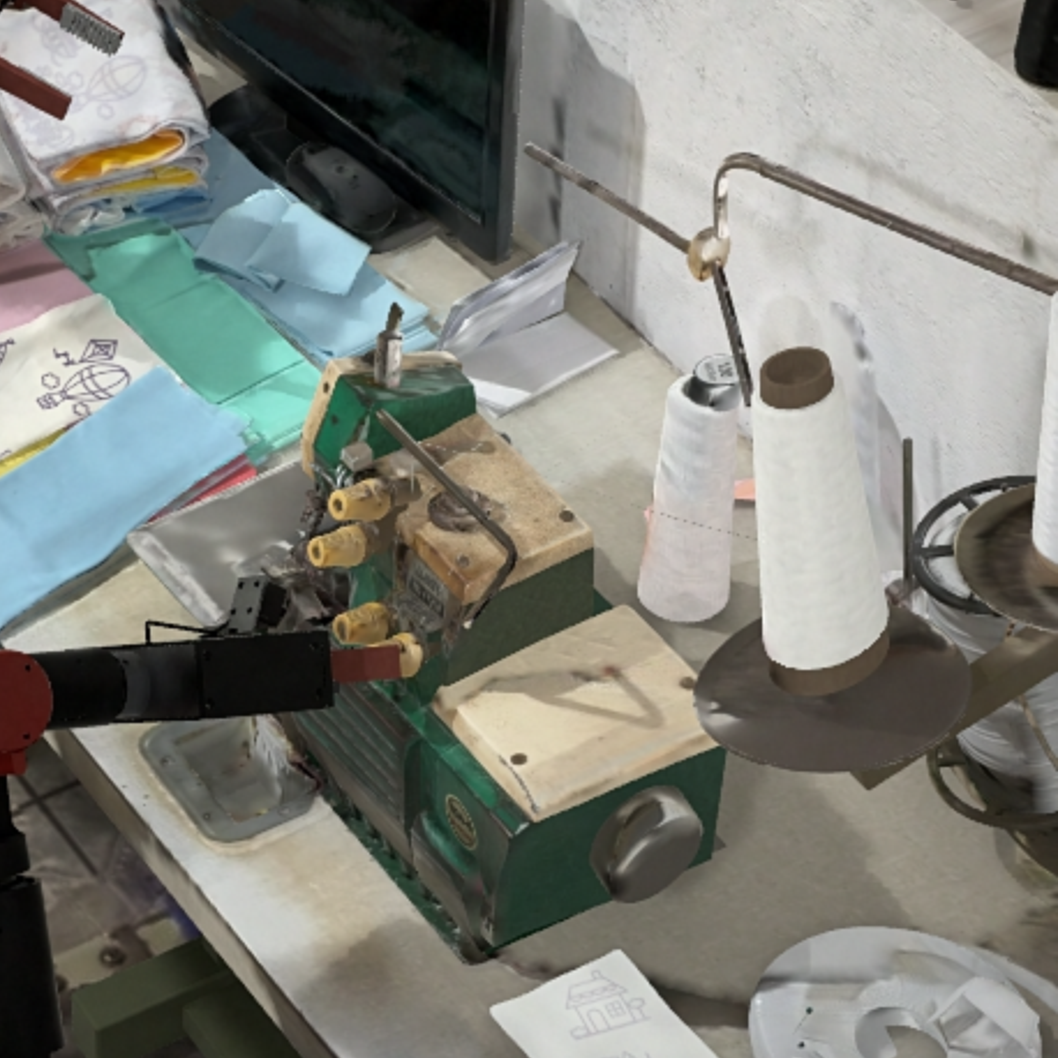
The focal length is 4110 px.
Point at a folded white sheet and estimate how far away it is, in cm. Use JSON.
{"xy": [493, 361], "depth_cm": 283.2}
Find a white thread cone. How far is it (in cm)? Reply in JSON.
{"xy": [816, 634], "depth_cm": 207.1}
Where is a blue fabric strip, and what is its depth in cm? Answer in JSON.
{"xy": [132, 481], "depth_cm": 270.4}
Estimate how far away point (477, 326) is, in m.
2.803
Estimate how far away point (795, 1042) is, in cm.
236.6
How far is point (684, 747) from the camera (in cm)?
238.8
